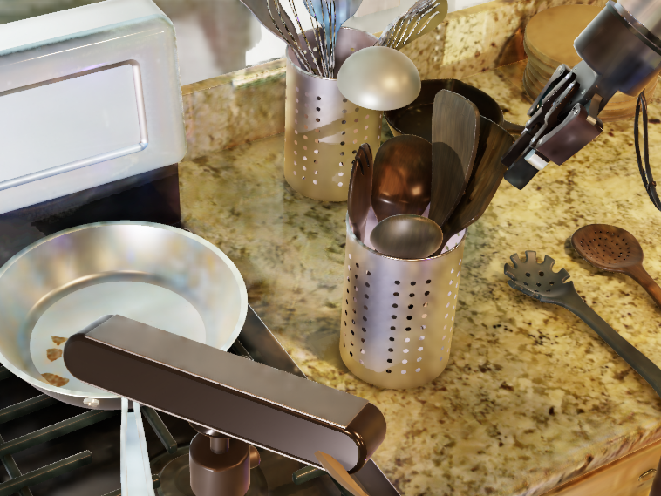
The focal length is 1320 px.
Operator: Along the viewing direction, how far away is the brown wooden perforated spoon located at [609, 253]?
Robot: Looks like 1.55m.
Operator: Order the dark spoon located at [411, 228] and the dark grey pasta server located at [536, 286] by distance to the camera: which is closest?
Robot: The dark spoon is nearer the lens.
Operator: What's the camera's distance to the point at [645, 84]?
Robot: I'd say 1.15m.
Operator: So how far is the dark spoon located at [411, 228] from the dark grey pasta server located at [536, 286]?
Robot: Approximately 0.32m.
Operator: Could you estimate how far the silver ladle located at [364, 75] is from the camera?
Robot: The camera is 1.40m from the silver ladle located at [364, 75].
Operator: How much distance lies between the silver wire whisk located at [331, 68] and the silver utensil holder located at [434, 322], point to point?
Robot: Looks like 0.37m.
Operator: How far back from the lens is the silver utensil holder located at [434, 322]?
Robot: Looks like 1.32m.
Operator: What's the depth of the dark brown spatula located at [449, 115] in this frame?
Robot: I'd estimate 1.27m.
